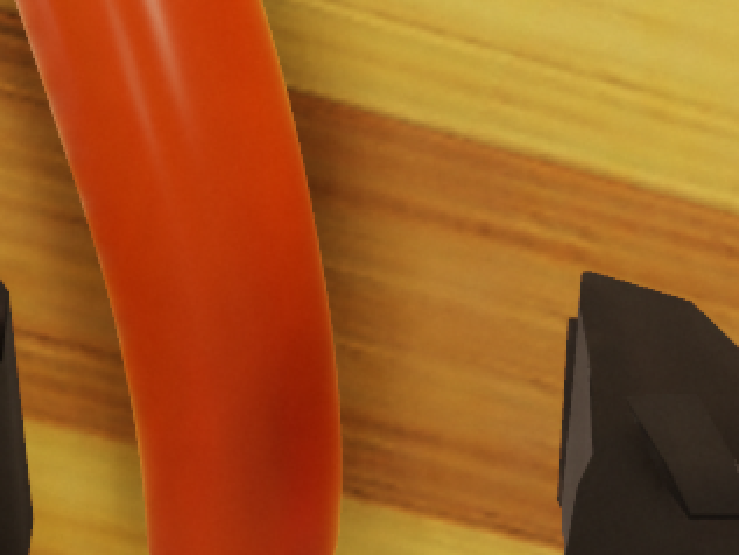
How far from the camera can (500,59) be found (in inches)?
7.21

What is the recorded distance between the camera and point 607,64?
0.183 meters

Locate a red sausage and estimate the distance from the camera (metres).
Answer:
[108,19], 0.153 metres

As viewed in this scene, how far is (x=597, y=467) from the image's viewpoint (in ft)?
0.319

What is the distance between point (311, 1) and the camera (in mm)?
180

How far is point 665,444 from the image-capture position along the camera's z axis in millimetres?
98

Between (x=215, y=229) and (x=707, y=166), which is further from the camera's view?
(x=707, y=166)

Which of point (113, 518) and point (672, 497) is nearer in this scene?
point (672, 497)

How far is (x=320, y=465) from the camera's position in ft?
0.602

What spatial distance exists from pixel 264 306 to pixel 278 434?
1.8cm

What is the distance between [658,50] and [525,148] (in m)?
0.022

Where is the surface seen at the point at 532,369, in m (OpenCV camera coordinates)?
(0.023, 0.013, 0.202)

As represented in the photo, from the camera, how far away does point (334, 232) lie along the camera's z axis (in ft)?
0.635

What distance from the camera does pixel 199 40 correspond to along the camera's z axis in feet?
0.511

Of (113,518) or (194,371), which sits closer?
(194,371)

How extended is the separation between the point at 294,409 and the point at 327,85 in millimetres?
43

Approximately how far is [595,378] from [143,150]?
0.070 meters

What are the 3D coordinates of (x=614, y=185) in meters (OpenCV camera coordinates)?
(0.033, -0.013, 0.190)
